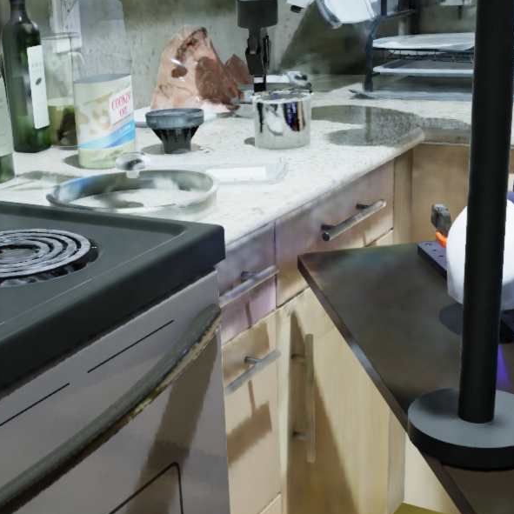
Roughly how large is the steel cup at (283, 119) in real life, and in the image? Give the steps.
Real span ≈ 8.9 cm
Edges: (254, 119), (310, 119)
Span in pixels = 310 − 254 = 56 px
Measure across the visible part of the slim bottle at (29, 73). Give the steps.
Real span ≈ 6.5 cm
Edges: (5, 77), (44, 72)
Span in pixels = √((44 − 5)² + (77 − 72)²) = 39 px
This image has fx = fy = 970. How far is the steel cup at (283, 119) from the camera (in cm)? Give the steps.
Depth = focal length × real span ÷ span in pixels = 970 × 8.9 ÷ 56 = 154.2 cm
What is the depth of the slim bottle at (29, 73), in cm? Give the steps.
Depth = focal length × real span ÷ span in pixels = 970 × 6.5 ÷ 39 = 161.7 cm
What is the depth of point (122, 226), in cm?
100.3
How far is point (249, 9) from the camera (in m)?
1.711
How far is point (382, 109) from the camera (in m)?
1.821
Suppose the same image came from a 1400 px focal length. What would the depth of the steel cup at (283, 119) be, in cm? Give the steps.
Depth = focal length × real span ÷ span in pixels = 1400 × 8.9 ÷ 56 = 222.5 cm
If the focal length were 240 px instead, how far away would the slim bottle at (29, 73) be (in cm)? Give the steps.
Depth = focal length × real span ÷ span in pixels = 240 × 6.5 ÷ 39 = 40.0 cm
